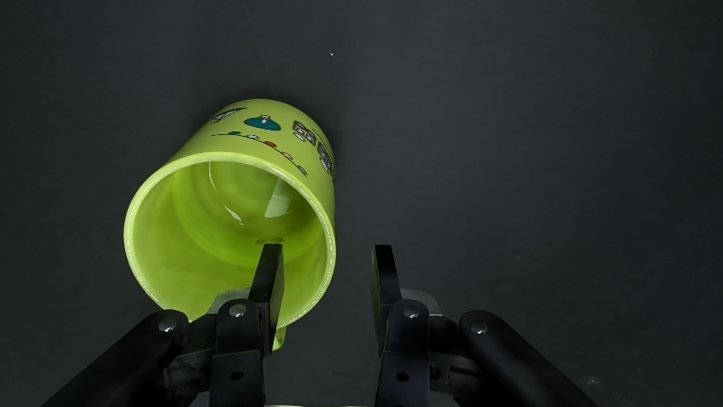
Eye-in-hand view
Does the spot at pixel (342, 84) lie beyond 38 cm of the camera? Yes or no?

no

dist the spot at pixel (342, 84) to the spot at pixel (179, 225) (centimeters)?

11.4 cm

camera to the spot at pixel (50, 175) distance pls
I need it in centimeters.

26.3 cm

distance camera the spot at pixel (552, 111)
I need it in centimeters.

26.2 cm

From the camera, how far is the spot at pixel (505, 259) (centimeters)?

30.3 cm

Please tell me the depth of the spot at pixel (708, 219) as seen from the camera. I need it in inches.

11.7 in

